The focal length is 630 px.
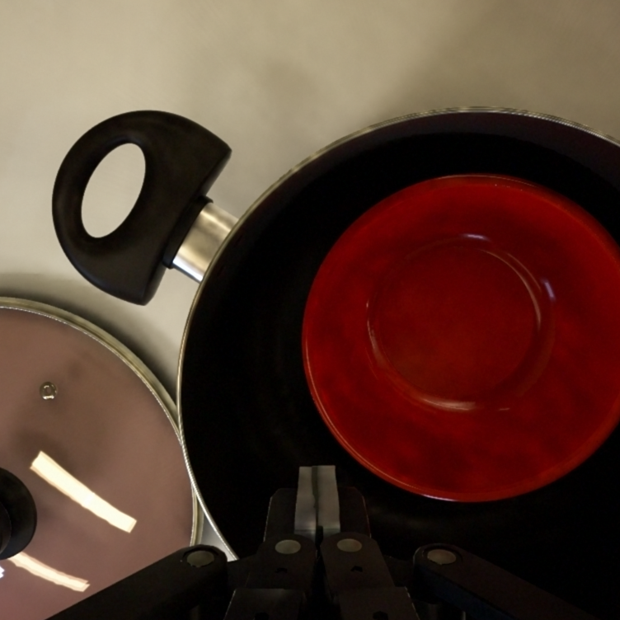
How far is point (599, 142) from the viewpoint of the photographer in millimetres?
247

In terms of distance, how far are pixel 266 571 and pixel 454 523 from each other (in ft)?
0.915

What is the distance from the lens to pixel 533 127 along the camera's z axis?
261mm

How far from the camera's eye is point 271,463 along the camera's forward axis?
0.367 metres

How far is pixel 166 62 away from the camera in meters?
0.355

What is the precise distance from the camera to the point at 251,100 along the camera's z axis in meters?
0.354

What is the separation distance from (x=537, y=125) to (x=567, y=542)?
0.222 meters

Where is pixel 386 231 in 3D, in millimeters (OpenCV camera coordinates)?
(40, -41, 330)

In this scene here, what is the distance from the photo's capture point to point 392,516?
1.243 feet

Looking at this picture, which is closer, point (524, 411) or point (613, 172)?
point (613, 172)

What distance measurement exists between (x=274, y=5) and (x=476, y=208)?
15.5 cm

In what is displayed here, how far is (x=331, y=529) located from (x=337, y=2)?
0.963 ft

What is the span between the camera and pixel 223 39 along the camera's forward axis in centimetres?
35.0

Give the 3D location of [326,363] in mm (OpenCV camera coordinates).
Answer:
(8, 28, 330)

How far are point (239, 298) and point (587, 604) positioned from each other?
0.747 feet

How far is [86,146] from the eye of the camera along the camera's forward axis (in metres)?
0.253

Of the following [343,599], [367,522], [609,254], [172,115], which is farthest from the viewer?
[609,254]

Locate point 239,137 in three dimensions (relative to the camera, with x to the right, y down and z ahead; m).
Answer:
(-0.040, -0.097, 0.358)

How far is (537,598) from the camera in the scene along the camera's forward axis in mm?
113

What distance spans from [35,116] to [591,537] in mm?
385

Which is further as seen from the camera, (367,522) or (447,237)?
(447,237)

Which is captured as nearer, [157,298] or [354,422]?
[354,422]

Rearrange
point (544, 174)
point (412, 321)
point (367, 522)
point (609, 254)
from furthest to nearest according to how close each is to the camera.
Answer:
point (412, 321), point (544, 174), point (609, 254), point (367, 522)
